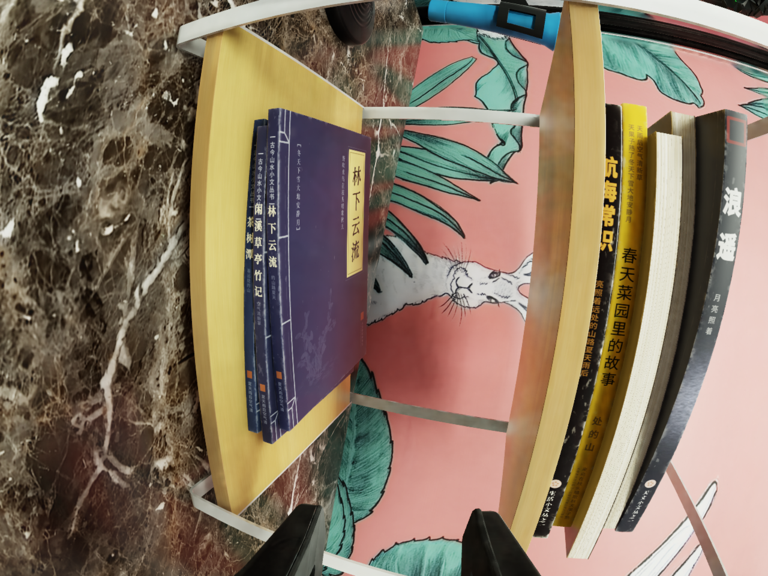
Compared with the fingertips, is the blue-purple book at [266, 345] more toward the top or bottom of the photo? The blue-purple book at [266, 345] is closer to the top edge than the fingertips.
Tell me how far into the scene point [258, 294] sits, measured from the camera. It's 20.3 centimetres away.
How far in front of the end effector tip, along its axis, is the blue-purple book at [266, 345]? 12.0 centimetres along the approach axis.
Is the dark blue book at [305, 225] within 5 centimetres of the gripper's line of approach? No
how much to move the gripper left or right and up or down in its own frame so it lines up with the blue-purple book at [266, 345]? Shift 7.3 centimetres to the left and 1.2 centimetres down.
